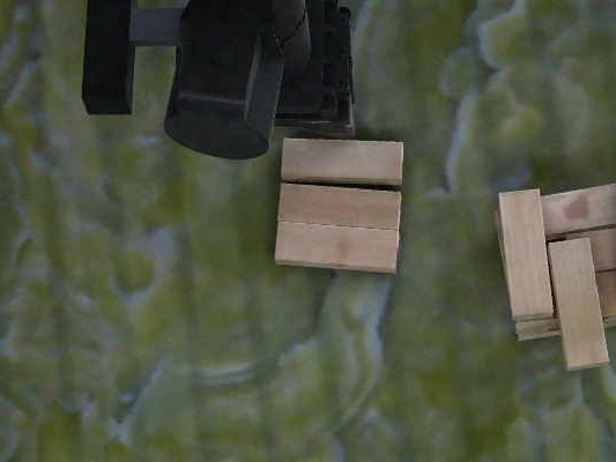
I'd like the distance from the camera to the spot at (236, 407). In meters, please. Round it. Return JSON.
=> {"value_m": 1.3}
Which one is closer to the lens, the spot at (499, 168) or the spot at (216, 21), in this image? Return JSON.
=> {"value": "spot at (216, 21)"}
Where along the depth axis is the spot at (258, 214), counting from the camera (meters)? Round it. Return JSON.
=> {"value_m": 1.3}
If I'm looking through this camera, how far away is the spot at (408, 456) (meters)? Round it. Return JSON.
=> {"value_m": 1.3}
Next, the distance between the spot at (216, 21) and the spot at (0, 142). In meters, please. Round it. Return JSON.
=> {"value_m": 0.3}
How far is the spot at (58, 277) from me, looking through this camera (meters)? Round it. Return JSON.
=> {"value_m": 1.3}
